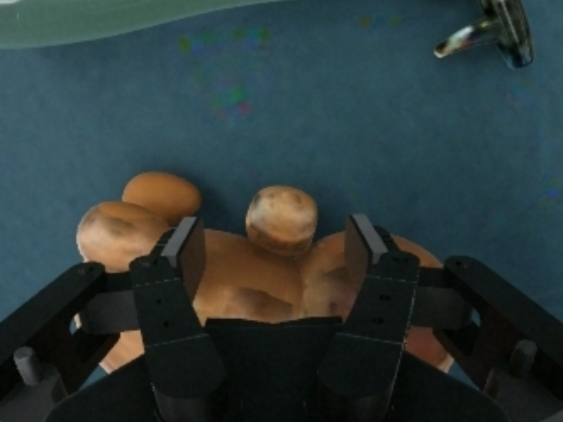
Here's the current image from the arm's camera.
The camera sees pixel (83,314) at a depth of 10.2 centimeters.
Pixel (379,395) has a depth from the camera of 5.3 centimeters.
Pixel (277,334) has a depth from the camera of 8.1 centimeters.
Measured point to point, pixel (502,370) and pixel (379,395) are 3.9 centimeters apart.
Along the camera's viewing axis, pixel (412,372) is 6.8 centimeters out.
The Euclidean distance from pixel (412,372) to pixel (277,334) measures 2.9 centimeters.
